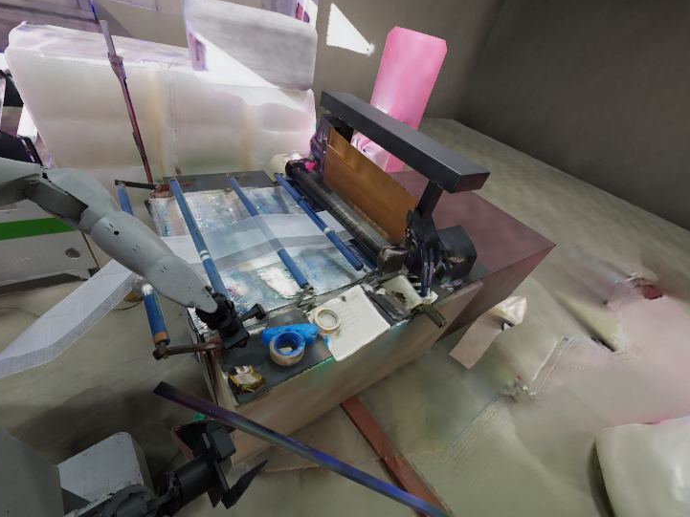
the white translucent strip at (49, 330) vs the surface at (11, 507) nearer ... The surface at (11, 507)
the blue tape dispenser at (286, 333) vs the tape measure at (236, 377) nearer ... The tape measure
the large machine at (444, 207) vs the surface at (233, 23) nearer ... The surface at (233, 23)
